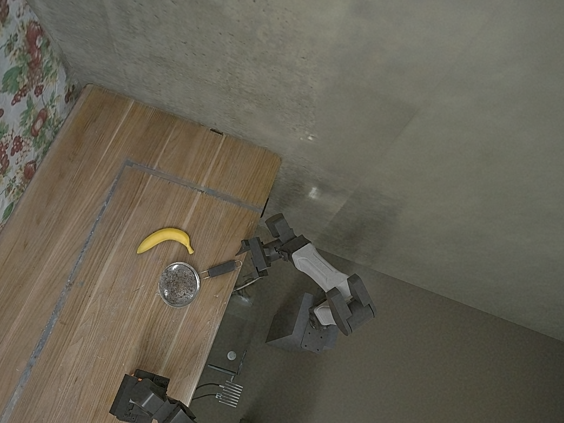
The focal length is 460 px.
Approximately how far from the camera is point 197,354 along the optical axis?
4.591 feet

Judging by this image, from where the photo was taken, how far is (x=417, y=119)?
1.207m

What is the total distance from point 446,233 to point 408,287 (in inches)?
30.21

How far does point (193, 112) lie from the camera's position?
157.3 cm

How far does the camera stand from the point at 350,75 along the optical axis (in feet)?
3.738

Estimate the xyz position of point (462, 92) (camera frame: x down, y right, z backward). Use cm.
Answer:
(-27.4, 41.6, -106.5)

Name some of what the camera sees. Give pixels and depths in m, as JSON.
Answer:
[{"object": "silver sieve", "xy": [223, 269], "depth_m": 1.470}, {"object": "yellow banana", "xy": [160, 238], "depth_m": 1.456}]

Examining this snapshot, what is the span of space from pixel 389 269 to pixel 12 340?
1681 millimetres

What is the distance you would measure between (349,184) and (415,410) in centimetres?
130.7

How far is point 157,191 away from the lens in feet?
5.039

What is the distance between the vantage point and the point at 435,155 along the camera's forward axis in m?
1.327

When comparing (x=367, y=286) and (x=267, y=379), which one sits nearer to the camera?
(x=267, y=379)

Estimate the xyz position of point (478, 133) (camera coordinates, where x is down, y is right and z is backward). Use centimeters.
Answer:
(-19.8, 50.0, -117.7)

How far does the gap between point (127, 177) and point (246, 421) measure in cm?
130.1

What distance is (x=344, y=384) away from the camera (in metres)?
2.269

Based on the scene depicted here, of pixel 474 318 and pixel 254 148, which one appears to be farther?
pixel 474 318

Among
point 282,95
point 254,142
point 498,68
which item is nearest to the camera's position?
point 498,68

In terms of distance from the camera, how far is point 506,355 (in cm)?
242.0
